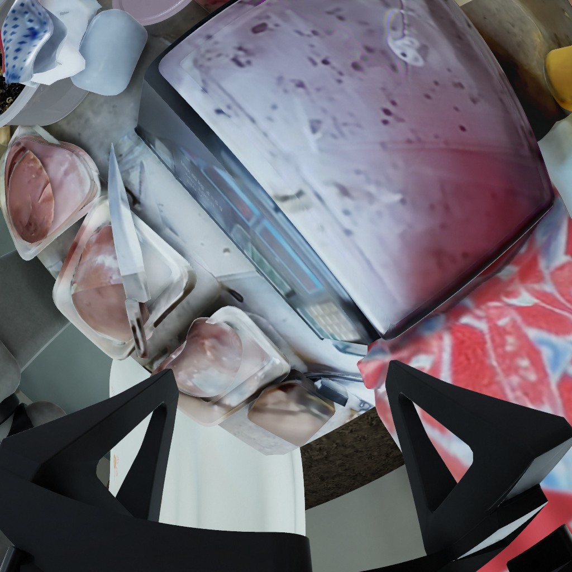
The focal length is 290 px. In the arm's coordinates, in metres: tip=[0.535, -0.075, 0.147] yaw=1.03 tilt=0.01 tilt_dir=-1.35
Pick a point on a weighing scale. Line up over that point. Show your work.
Weighing scale: pixel (410, 91)
Where the gripper would land: (279, 257)
Gap right in the image ≈ 0.096 m
Gap up in the image ≈ 0.141 m
Image right, in the arm's axes = (cos(yaw), sin(yaw)) = (cos(1.03), sin(1.03)) = (0.515, 0.857)
Image up, in the arm's axes = (-sin(yaw), cos(yaw)) = (-0.857, 0.515)
Move = gap right × image right + gap up × image up = 0.096 × (0.515, 0.857) + 0.141 × (-0.857, 0.515) = (-0.071, 0.155) m
New position = tip + move = (0.535, -0.075) + (-0.071, 0.155) = (0.464, 0.080) m
Length of the move = √((-0.071)² + 0.155²) = 0.170 m
Lined up already (within 0.02 m)? 0.170 ≥ 0.02, so no
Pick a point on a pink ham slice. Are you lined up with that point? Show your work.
Pink ham slice: pixel (29, 184)
Where the gripper would land: (279, 257)
Gap right in the image ≈ -0.299 m
Gap up in the image ≈ 0.106 m
Image right, in the arm's axes = (cos(yaw), sin(yaw)) = (cos(1.03), sin(1.03)) = (0.515, 0.857)
Image up, in the arm's axes = (-sin(yaw), cos(yaw)) = (-0.857, 0.515)
Move = gap right × image right + gap up × image up = -0.299 × (0.515, 0.857) + 0.106 × (-0.857, 0.515) = (-0.245, -0.202) m
New position = tip + move = (0.535, -0.075) + (-0.245, -0.202) = (0.290, -0.277) m
Length of the move = √((-0.245)² + (-0.202)²) = 0.318 m
Lined up (within 0.02 m)? 0.318 ≥ 0.02, so no
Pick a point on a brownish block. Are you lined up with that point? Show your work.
Brownish block: pixel (286, 416)
Where the gripper would land: (279, 257)
Gap right in the image ≈ 0.003 m
Gap up in the image ≈ -0.246 m
Image right, in the arm's axes = (cos(yaw), sin(yaw)) = (cos(1.03), sin(1.03)) = (0.515, 0.857)
Image up, in the arm's axes = (-sin(yaw), cos(yaw)) = (-0.857, 0.515)
Move = gap right × image right + gap up × image up = 0.003 × (0.515, 0.857) + (-0.246) × (-0.857, 0.515) = (0.212, -0.124) m
New position = tip + move = (0.535, -0.075) + (0.212, -0.124) = (0.747, -0.199) m
Length of the move = √(0.212² + (-0.124)²) = 0.246 m
Lined up (within 0.02 m)? 0.246 ≥ 0.02, so no
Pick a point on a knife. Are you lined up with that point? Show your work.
Knife: pixel (129, 279)
Where the gripper would land: (279, 257)
Gap right in the image ≈ -0.171 m
Gap up in the image ≈ -0.027 m
Image right, in the arm's axes = (cos(yaw), sin(yaw)) = (cos(1.03), sin(1.03)) = (0.515, 0.857)
Image up, in the arm's axes = (-sin(yaw), cos(yaw)) = (-0.857, 0.515)
Move = gap right × image right + gap up × image up = -0.171 × (0.515, 0.857) + (-0.027) × (-0.857, 0.515) = (-0.065, -0.160) m
New position = tip + move = (0.535, -0.075) + (-0.065, -0.160) = (0.470, -0.235) m
Length of the move = √((-0.065)² + (-0.160)²) = 0.173 m
Lined up (within 0.02 m)? 0.173 ≥ 0.02, so no
